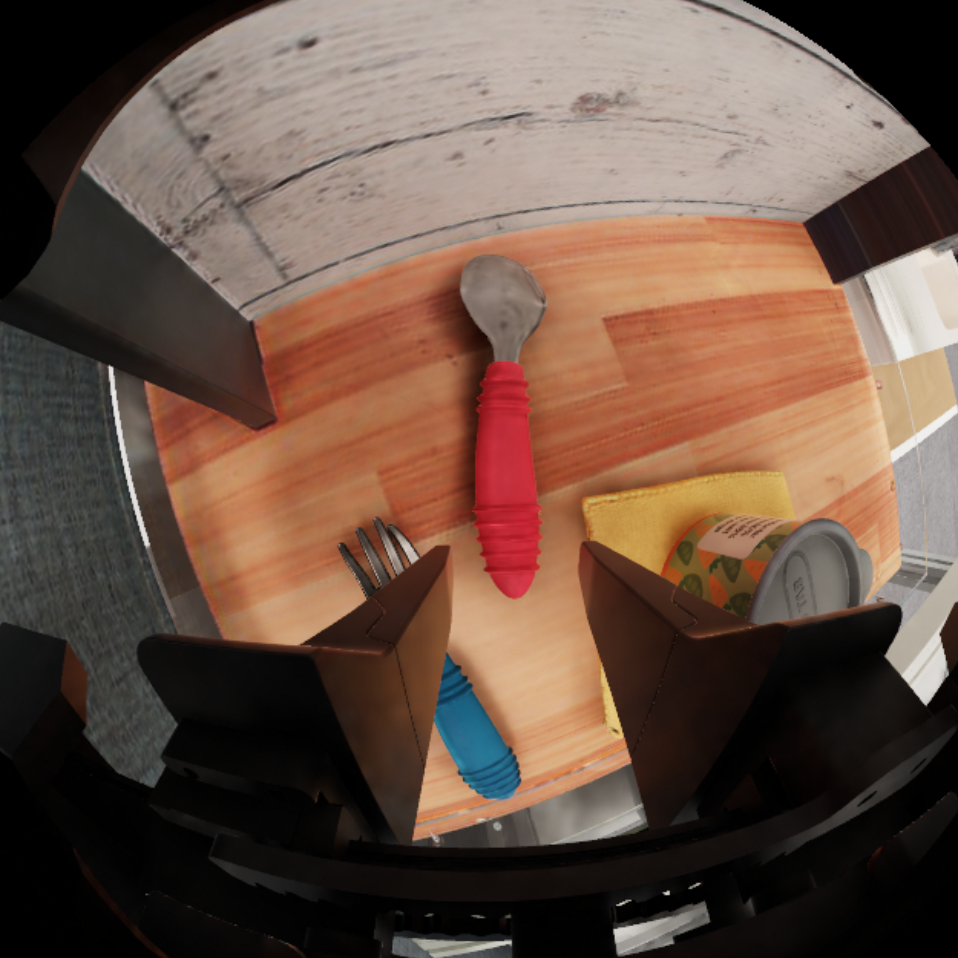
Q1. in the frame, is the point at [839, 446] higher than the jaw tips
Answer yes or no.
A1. Yes.

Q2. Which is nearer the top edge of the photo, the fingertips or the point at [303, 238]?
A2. The point at [303, 238] is nearer the top of the photo than the fingertips.

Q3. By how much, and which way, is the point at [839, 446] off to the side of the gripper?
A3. About 19.6 centimetres to the right.

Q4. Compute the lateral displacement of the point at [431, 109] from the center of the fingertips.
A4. Roughly 2.2 centimetres to the left for the point at [431, 109].

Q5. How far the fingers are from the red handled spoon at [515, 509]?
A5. The gap is 3.3 centimetres.

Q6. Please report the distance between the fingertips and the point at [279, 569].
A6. Around 9.6 centimetres, I'd say.

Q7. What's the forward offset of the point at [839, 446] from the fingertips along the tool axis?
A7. 7.7 centimetres in the pointing direction.

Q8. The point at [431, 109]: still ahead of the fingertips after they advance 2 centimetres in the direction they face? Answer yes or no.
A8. No.

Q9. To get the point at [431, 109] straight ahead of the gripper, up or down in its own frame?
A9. In the gripper's own frame, pointing straight at the point at [431, 109] requires the gripper to move up.

